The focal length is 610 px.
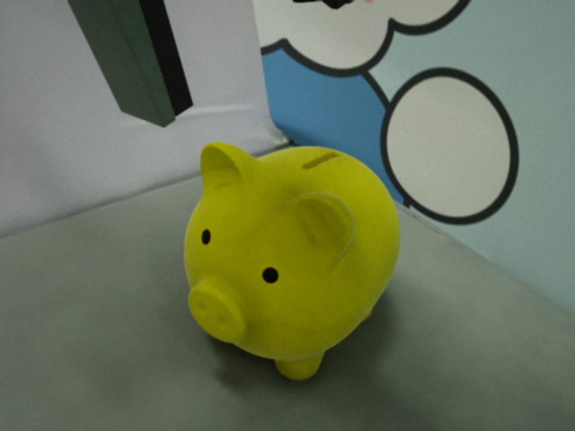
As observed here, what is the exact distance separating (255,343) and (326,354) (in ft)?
0.180

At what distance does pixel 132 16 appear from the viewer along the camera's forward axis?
156 mm

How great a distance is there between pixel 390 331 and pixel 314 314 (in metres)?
0.088

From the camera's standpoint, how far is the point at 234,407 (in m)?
0.269

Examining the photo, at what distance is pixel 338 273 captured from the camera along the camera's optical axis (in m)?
0.240

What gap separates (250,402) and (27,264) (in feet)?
0.482

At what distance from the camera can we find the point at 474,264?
36.7cm

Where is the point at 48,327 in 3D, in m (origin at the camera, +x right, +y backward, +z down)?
(-0.116, -0.294, 0.054)

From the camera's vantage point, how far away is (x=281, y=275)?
23.6 cm

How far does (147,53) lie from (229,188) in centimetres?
9.5

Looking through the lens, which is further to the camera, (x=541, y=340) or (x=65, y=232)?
(x=65, y=232)

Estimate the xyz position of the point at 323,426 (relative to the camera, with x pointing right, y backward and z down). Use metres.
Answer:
(0.016, -0.266, 0.093)

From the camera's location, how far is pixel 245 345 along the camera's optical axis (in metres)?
0.263

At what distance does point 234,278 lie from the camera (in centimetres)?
24.3

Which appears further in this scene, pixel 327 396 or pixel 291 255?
pixel 327 396

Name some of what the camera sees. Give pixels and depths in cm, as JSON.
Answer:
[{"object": "yellow piggy bank", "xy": [318, 250], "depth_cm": 23.5}]

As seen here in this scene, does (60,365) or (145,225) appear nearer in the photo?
(60,365)

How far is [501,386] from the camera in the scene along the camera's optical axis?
0.966ft
